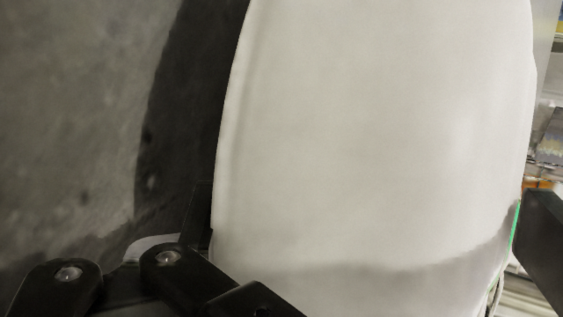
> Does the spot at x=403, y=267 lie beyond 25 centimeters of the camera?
Nope
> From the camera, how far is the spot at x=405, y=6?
Depth: 12.7 centimeters.
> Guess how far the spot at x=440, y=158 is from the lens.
About 12.3 centimeters.
